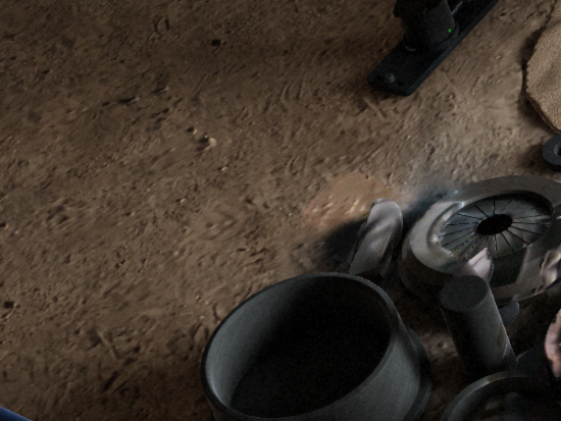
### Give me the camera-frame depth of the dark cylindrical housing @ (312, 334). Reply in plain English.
Depth: 2.64 metres.

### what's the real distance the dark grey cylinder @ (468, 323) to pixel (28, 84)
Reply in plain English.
Straight line: 0.97 metres.

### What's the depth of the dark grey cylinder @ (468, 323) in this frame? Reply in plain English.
2.45 metres.

